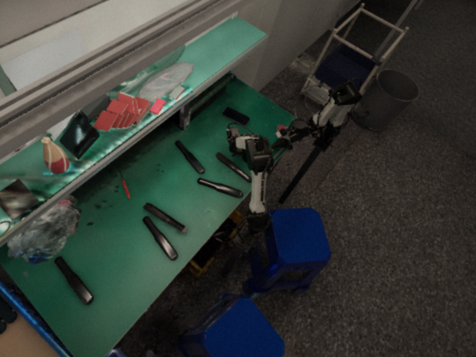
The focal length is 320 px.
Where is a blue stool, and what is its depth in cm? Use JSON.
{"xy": [306, 244], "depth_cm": 177.4}
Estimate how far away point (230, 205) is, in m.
1.536
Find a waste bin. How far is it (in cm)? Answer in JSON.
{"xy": [379, 113], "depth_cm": 292.5}
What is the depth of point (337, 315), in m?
2.146
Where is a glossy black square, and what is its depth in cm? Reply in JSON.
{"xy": [81, 140], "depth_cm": 114.8}
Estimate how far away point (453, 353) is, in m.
2.113
